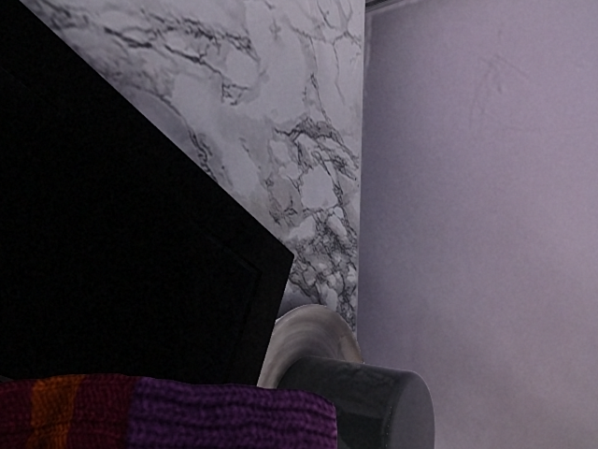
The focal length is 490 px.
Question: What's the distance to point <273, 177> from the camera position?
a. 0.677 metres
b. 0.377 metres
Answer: b

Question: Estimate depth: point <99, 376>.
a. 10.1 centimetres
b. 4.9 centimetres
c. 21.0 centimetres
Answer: a

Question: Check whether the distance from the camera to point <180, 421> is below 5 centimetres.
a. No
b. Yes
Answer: a

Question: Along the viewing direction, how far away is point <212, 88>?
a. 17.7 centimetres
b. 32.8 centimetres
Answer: b

